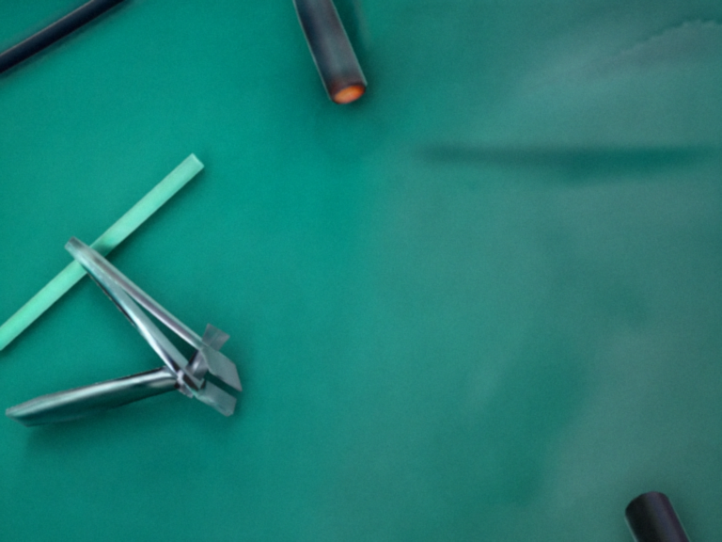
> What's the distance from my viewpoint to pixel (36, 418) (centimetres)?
44.6 cm
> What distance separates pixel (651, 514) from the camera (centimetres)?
35.8 cm
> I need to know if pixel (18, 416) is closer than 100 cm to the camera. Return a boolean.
True
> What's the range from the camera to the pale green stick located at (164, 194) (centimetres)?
45.9 cm
